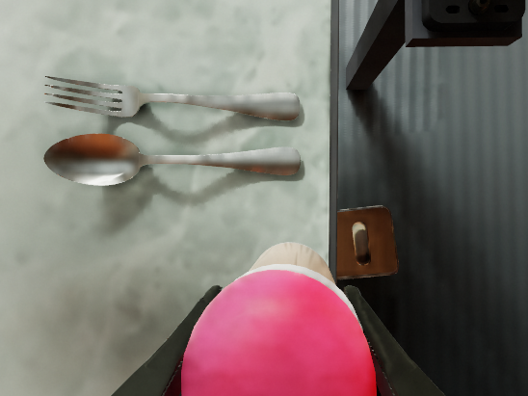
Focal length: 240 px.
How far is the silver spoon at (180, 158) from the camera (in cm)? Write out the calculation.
Actual size ≈ 19.0 cm
Opposite edges: (43, 158), (300, 158)
Apparent size = 300 - 43 = 257 px
Depth = focal length * actual size / apparent size = 240 * 19.0 / 257 = 17.7 cm
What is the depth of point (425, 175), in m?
0.50
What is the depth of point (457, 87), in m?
0.50
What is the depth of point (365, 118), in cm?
50.2
